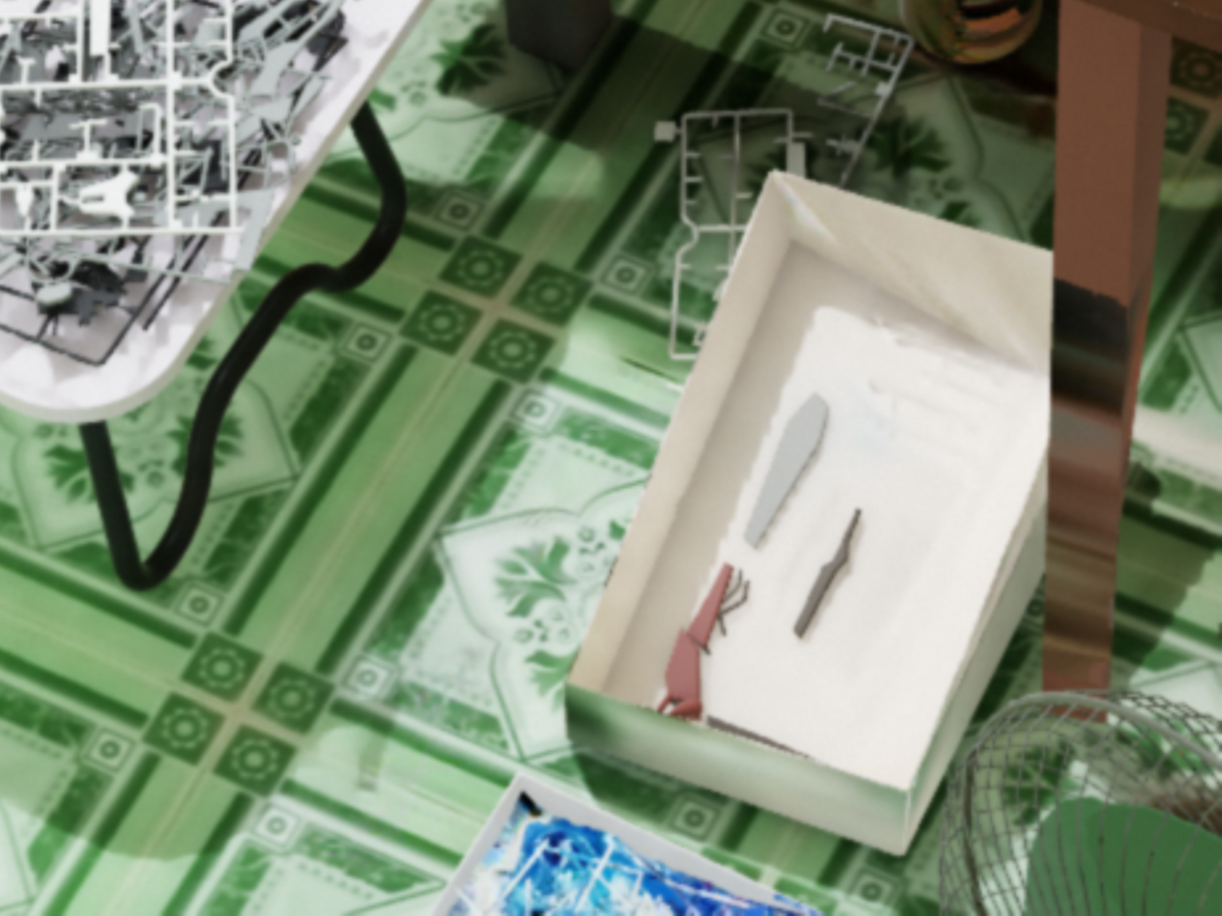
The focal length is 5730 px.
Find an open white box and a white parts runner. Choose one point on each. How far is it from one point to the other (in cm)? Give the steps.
Open white box: at (906, 611), depth: about 304.6 cm
White parts runner: at (98, 14), depth: about 298.8 cm
Offset in the image plane: about 53.2 cm
Depth offset = 304.6 - 298.8 = 5.8 cm
Total distance = sqrt(offset in the image plane^2 + depth offset^2) = sqrt(53.2^2 + 5.8^2) = 53.5 cm
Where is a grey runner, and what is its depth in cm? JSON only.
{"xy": [252, 238], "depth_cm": 289.9}
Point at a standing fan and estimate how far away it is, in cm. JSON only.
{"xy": [1138, 864], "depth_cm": 241.8}
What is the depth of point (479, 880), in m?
2.94
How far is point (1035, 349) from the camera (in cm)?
306.1
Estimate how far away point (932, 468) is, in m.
3.07
